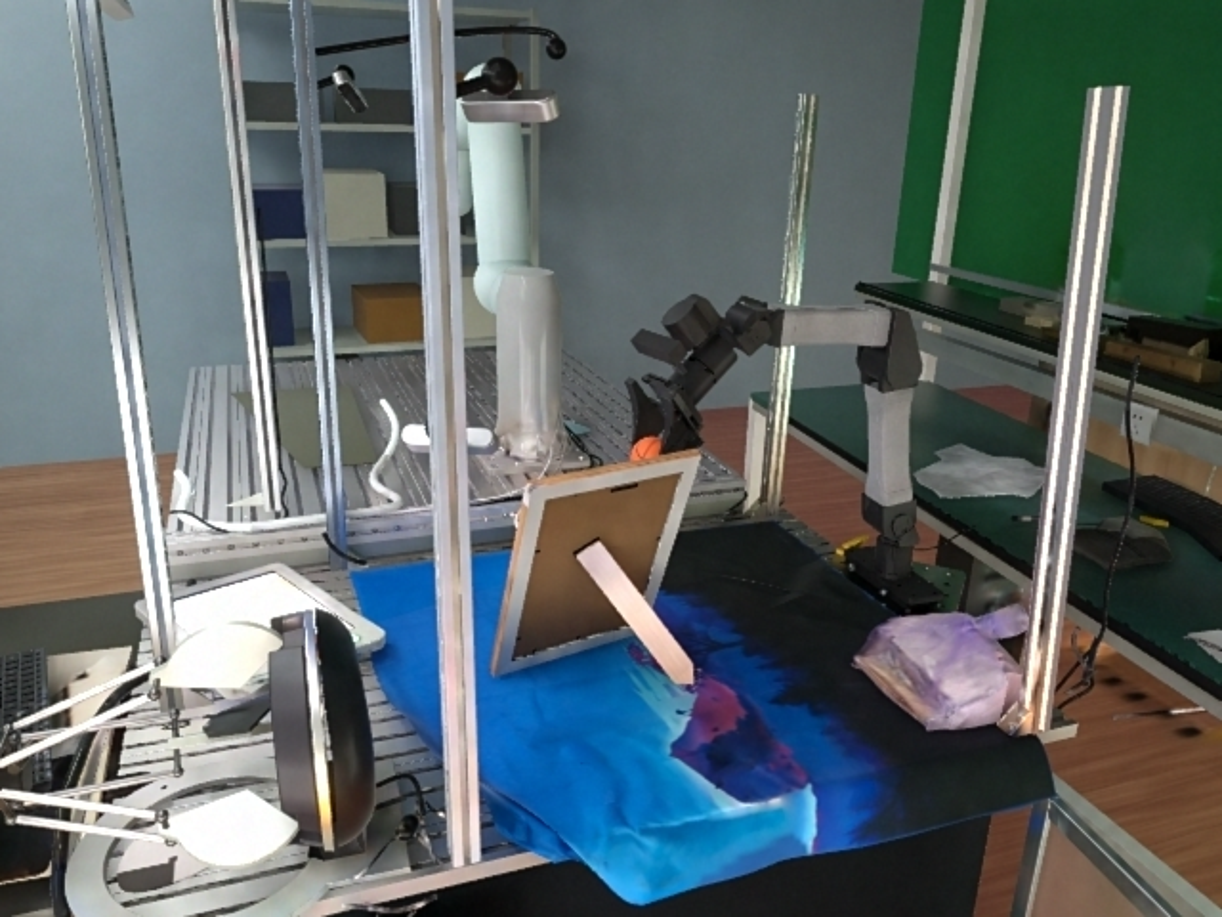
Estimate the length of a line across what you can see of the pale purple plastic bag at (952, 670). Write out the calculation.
Actual size ≈ 19.6 cm
Edge pixels: (870, 679), (1017, 663)
Apparent size = √((1017 - 870)² + (679 - 663)²) = 148 px
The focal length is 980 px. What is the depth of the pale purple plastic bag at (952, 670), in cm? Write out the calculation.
Distance = focal length × actual size / apparent size = 980 × 19.6 / 148 = 129.8 cm
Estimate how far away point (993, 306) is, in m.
2.621
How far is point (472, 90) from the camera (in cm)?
82.6
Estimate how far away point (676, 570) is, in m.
1.738
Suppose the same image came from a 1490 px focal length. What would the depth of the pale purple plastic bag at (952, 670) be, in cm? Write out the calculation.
Distance = focal length × actual size / apparent size = 1490 × 19.6 / 148 = 197.3 cm
